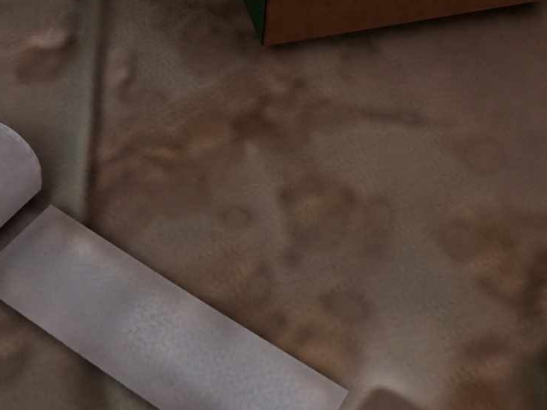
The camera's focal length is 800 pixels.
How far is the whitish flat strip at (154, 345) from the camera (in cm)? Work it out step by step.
True span ~ 3.9 cm
Edges: (128, 388), (188, 292)
Span in pixels = sqrt((188 - 128)**2 + (388 - 292)**2) = 113 px
Depth = focal length * true span / span in pixels = 800 * 3.9 / 113 = 27.6 cm
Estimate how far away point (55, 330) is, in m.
0.27
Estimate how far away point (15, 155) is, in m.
0.28
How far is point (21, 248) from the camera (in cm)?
28.8
